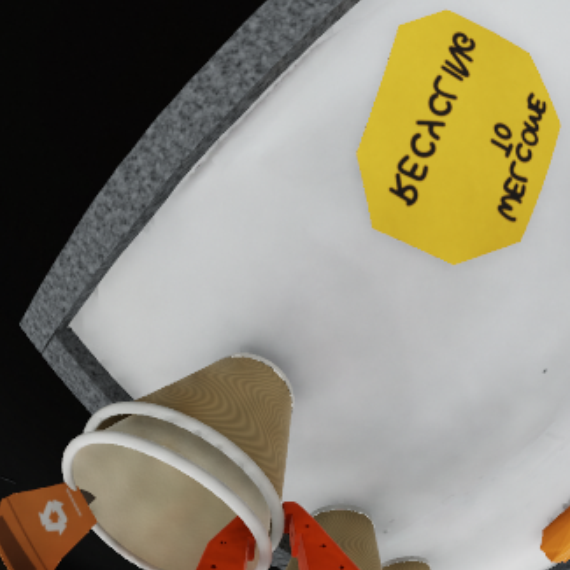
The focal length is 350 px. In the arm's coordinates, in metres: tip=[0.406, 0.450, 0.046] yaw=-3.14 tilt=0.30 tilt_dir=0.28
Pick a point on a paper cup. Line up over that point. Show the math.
Paper cup: pixel (148, 465)
Where the gripper would land: (273, 407)
Gap right in the image ~ -0.049 m
Gap up in the image ~ -0.017 m
Image right, in the arm's axes = (cos(yaw), sin(yaw)) = (cos(-3.14), sin(-3.14)) = (-1.000, -0.002)
Image up, in the arm's axes = (-sin(yaw), cos(yaw)) = (0.002, -1.000)
Move = gap right * image right + gap up * image up = -0.049 * (-1.000, -0.002) + (-0.017) * (0.002, -1.000) = (0.049, 0.017) m
New position = tip + move = (0.406, 0.450) + (0.049, 0.017) = (0.455, 0.467) m
Length of the move = sqrt(0.049**2 + 0.017**2) = 0.052 m
Lined up already (within 0.02 m)? 0.052 >= 0.02, so no
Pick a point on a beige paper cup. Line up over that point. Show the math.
Beige paper cup: pixel (244, 418)
Where the gripper would land: (273, 407)
Gap right in the image ~ -0.002 m
Gap up in the image ~ 0.028 m (measured parallel to the ground, though from here the point appears below the landing spot)
Image right, in the arm's axes = (cos(yaw), sin(yaw)) = (cos(-3.14), sin(-3.14)) = (-1.000, -0.002)
Image up, in the arm's axes = (-sin(yaw), cos(yaw)) = (0.002, -1.000)
Move = gap right * image right + gap up * image up = -0.002 * (-1.000, -0.002) + 0.028 * (0.002, -1.000) = (0.002, -0.028) m
New position = tip + move = (0.406, 0.450) + (0.002, -0.028) = (0.408, 0.422) m
Length of the move = sqrt(0.002**2 + (-0.028)**2) = 0.028 m
Lined up already (within 0.02 m)? 0.028 >= 0.02, so no
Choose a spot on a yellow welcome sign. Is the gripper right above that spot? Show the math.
Yellow welcome sign: pixel (456, 97)
Where the gripper would land: (273, 407)
Gap right in the image ~ 0.085 m
Gap up in the image ~ 0.157 m
Image right, in the arm's axes = (cos(yaw), sin(yaw)) = (cos(-3.14), sin(-3.14)) = (-1.000, -0.002)
Image up, in the arm's axes = (-sin(yaw), cos(yaw)) = (0.002, -1.000)
Move = gap right * image right + gap up * image up = 0.085 * (-1.000, -0.002) + 0.157 * (0.002, -1.000) = (-0.085, -0.157) m
New position = tip + move = (0.406, 0.450) + (-0.085, -0.157) = (0.321, 0.293) m
Length of the move = sqrt((-0.085)**2 + (-0.157)**2) = 0.179 m
Lined up (within 0.02 m)? 0.179 >= 0.02, so no
